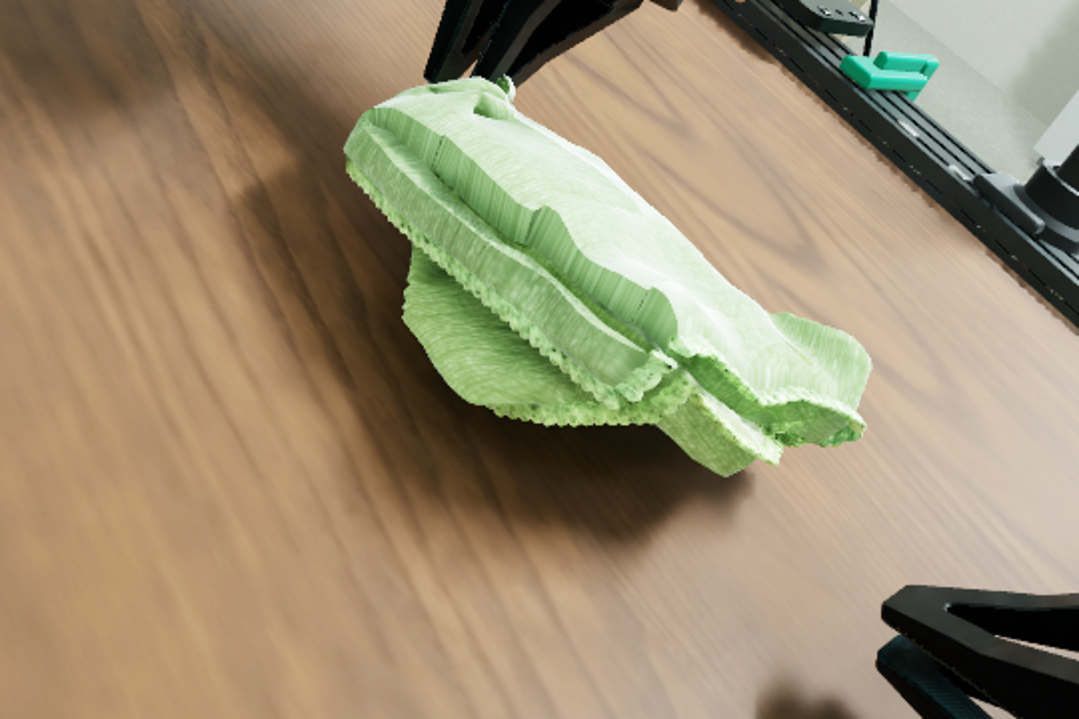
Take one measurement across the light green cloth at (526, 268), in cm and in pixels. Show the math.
Actual size ~ 15.6 cm
Opposite edges: (350, 135), (779, 459)
Size in pixels = sqrt((779 - 350)**2 + (459 - 135)**2) = 538 px
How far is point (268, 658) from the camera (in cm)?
24.7
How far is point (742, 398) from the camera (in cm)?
32.7
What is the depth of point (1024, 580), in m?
0.404
